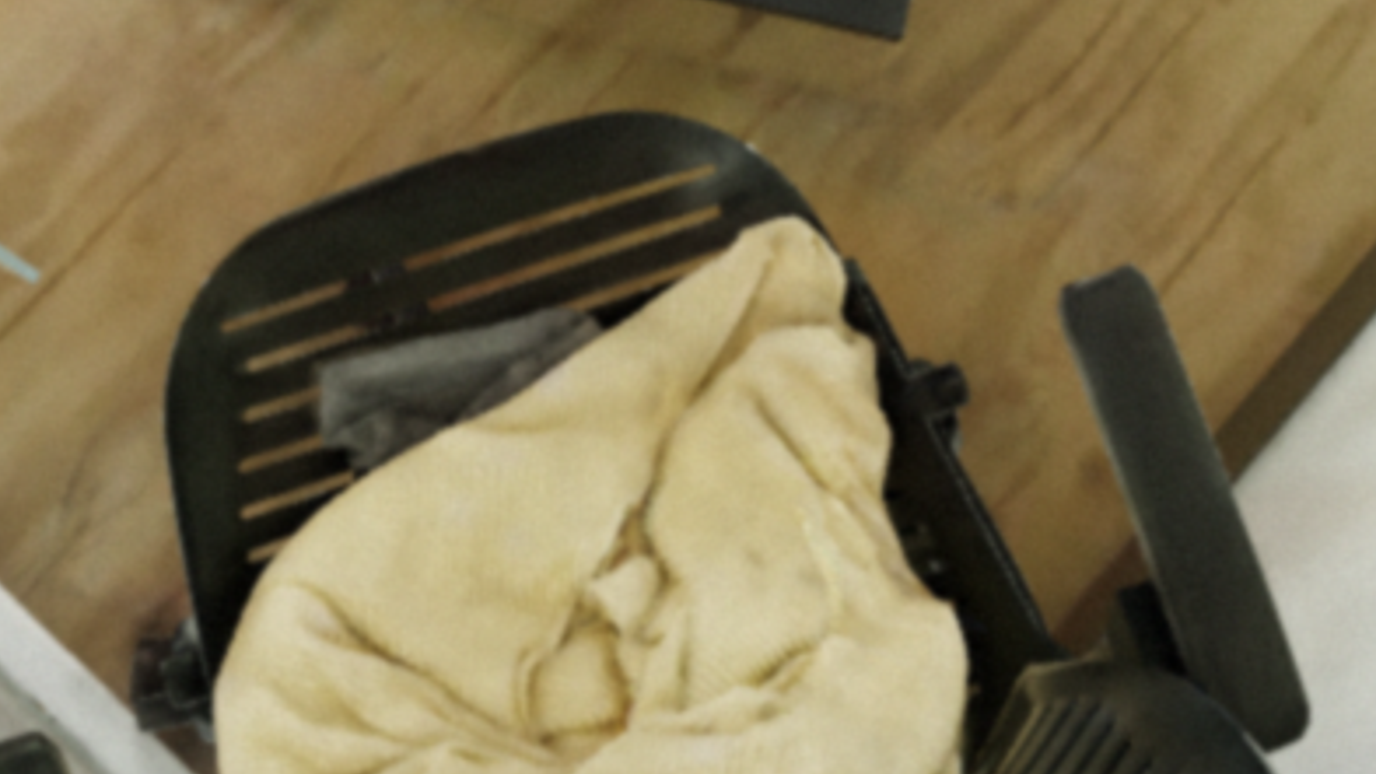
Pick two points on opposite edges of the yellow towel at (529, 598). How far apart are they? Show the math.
Real size ≈ 38.1 cm
Edges: (245, 610), (920, 582)
Size in pixels = √((920 − 245)² + (610 − 582)²) = 676 px
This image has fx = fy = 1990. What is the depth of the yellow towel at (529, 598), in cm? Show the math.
Distance from the camera = focal length × real size ÷ size in pixels = 1990 × 38.1 ÷ 676 = 112.2 cm
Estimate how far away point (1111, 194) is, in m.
1.737
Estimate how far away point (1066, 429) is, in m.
1.689
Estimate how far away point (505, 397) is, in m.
1.152
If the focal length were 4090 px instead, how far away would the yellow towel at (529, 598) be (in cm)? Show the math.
Distance from the camera = focal length × real size ÷ size in pixels = 4090 × 38.1 ÷ 676 = 230.5 cm
